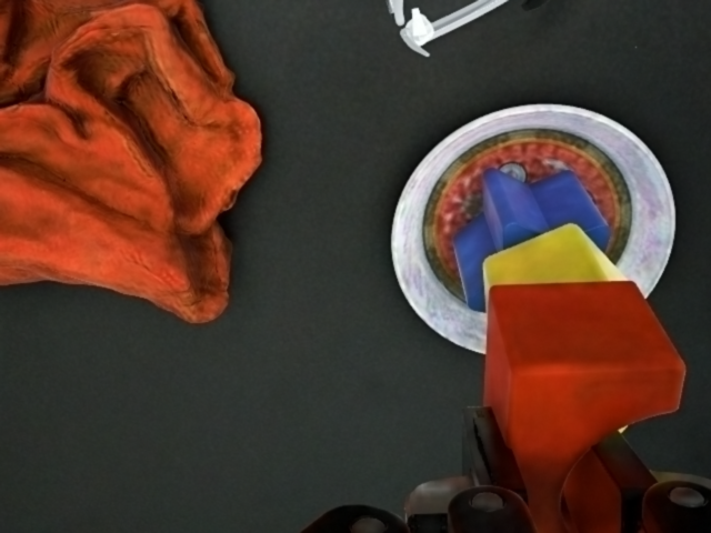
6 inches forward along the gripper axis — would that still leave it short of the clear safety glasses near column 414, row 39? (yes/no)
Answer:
No.
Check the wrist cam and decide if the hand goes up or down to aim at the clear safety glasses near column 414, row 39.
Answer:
up
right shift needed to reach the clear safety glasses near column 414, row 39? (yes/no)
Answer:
No.
